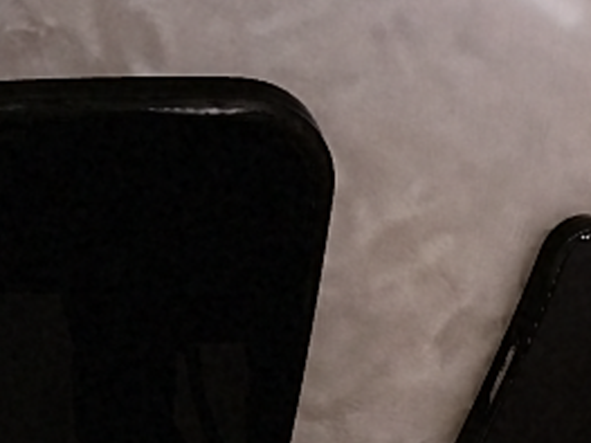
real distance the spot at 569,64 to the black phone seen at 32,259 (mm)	165
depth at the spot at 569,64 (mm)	204
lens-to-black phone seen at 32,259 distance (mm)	109
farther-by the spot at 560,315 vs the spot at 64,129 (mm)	111
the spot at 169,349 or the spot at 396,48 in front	spot at 169,349
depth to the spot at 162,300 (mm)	118
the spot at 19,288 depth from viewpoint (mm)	112
